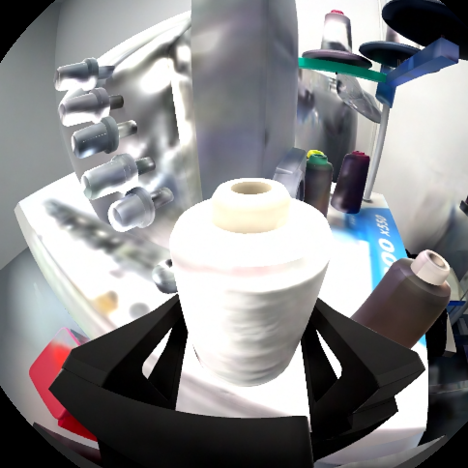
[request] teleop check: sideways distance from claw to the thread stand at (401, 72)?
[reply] That's 23.9 cm right.
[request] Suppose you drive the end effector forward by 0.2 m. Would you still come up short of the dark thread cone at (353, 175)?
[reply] yes
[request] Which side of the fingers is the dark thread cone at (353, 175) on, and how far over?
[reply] Something like 19.9 cm right.
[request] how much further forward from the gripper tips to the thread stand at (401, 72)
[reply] 18.2 cm ahead.
